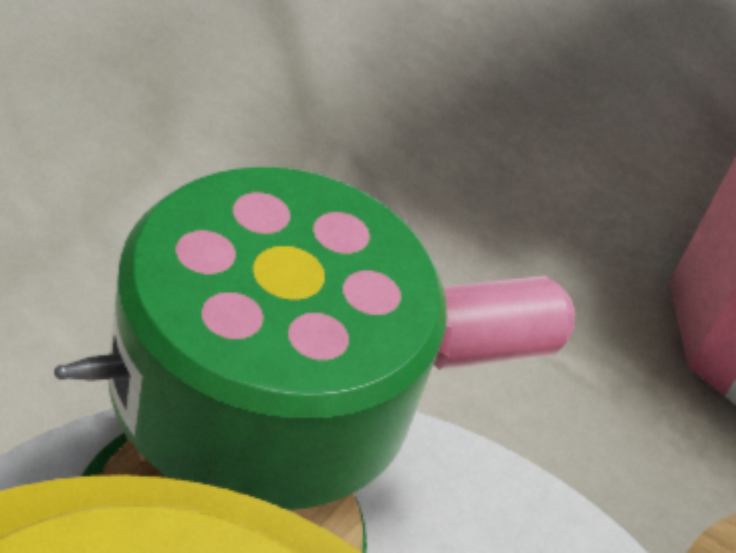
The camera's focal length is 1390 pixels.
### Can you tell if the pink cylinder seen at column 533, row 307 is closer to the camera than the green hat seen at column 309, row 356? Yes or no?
No.

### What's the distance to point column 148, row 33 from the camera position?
49.7 centimetres.

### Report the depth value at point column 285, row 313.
20.6 centimetres.

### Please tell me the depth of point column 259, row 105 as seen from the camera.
48.2 centimetres.

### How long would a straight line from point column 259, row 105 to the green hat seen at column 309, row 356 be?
29.1 centimetres.

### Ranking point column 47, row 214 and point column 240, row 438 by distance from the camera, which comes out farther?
Point column 47, row 214.

